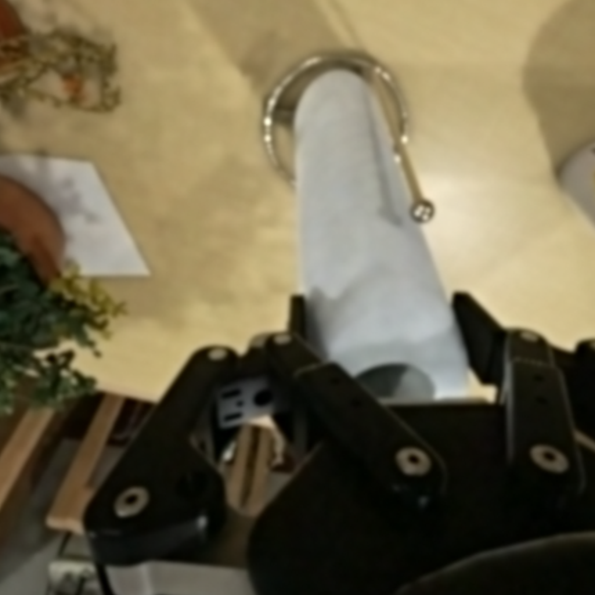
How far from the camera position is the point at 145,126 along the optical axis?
375 millimetres

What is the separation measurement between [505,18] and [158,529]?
1.325 feet

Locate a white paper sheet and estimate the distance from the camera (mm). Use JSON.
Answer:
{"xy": [118, 253], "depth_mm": 467}

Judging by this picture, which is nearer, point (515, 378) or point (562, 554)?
point (562, 554)

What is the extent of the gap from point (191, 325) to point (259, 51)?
337 mm

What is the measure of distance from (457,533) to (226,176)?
38.6 cm

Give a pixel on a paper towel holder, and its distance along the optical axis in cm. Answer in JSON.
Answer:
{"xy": [421, 206], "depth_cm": 15.2}

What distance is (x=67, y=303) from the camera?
1.288ft

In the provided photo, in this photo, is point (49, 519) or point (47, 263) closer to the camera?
point (47, 263)

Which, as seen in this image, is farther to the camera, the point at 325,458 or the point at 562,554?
the point at 325,458

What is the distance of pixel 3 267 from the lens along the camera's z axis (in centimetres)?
37.1

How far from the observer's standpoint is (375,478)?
74 millimetres

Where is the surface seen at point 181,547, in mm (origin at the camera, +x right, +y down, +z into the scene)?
(-19, 43, 72)

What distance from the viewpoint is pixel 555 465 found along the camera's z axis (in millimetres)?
70

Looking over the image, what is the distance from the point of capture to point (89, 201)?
1.397 feet

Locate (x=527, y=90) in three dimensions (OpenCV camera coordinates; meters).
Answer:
(0.208, -0.187, 0.336)

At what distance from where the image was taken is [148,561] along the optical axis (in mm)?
71

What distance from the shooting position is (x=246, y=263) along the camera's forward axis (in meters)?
0.470

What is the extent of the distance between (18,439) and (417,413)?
826 mm
